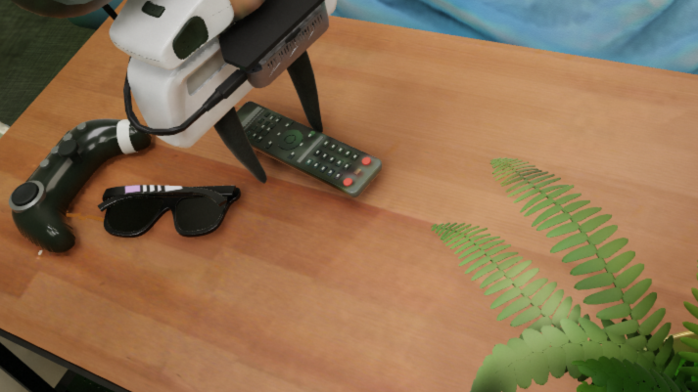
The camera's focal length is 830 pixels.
Compare the black game controller near <34, 196> with the green potted fern near <655, 367>: which one is closer to the camera?
A: the black game controller B: the green potted fern
-> B
Which is the more distant of the black sunglasses near <137, 216> and the spot at pixel <39, 368>?
A: the spot at pixel <39, 368> B: the black sunglasses near <137, 216>
-> A
How far is the spot at pixel <664, 319> from where the picture was taken?
A: 12 inches B: 24 inches C: 3 inches D: 6 inches
-> B
As seen in the photo, which lies farther from the camera: the dark grey remote control near <329, 170> or the spot at pixel <683, 33>?
A: the dark grey remote control near <329, 170> B: the spot at pixel <683, 33>
-> B
Distance of the spot at pixel <428, 11> from the lens?
A: 46 inches B: 100 inches
-> A
